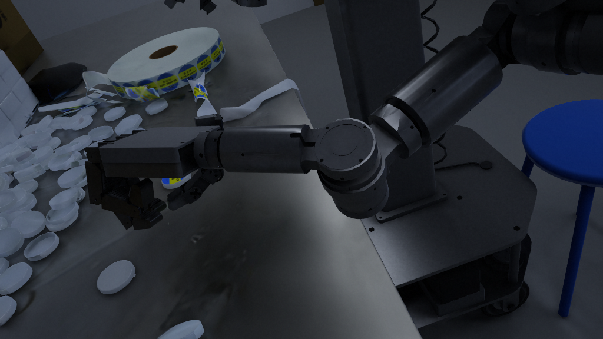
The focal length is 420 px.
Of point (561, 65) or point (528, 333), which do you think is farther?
point (528, 333)

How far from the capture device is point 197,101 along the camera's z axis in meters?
0.966

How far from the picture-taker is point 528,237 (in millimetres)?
1054

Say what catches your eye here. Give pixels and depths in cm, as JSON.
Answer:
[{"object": "white backing strip", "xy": [227, 113], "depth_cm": 84.4}, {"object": "stool", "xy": [571, 150], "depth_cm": 93.7}]

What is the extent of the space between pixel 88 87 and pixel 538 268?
1.349 meters

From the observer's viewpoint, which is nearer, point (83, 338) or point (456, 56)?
point (456, 56)

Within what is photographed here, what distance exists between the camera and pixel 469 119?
1.871m

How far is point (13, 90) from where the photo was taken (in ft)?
3.706

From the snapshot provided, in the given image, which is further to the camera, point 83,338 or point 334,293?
point 83,338

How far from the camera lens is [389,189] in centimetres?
94.5

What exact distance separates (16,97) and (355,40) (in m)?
0.946

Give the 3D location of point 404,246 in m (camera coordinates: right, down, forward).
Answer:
(0.224, 0.168, 0.908)

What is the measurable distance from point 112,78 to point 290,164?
0.860 m

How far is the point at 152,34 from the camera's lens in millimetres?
1521

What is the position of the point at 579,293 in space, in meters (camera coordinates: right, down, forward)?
(0.760, 0.339, 1.148)

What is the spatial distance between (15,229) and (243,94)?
496 millimetres

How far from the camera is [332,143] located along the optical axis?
0.413 meters

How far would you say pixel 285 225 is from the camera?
0.574 meters
